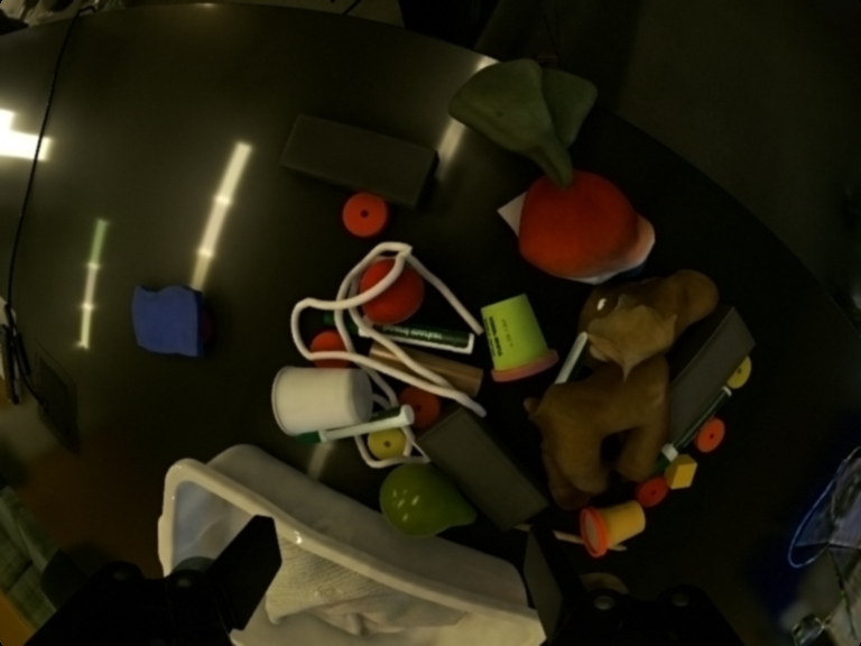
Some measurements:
**Question:** What's the minimum gripper opening that fits around the lime-green container at (506,324)?
**Answer:** approximately 3.8 cm

